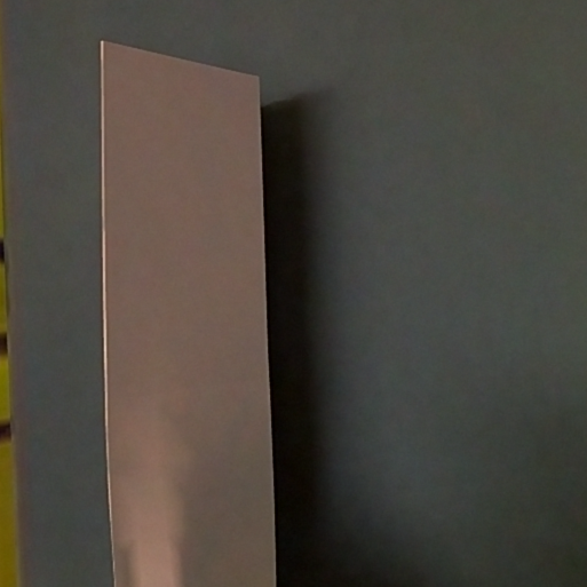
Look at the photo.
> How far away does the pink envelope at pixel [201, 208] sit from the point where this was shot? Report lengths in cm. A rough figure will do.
13 cm
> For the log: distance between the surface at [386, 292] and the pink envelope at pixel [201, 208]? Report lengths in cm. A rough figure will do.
4 cm
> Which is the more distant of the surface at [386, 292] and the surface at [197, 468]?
the surface at [386, 292]
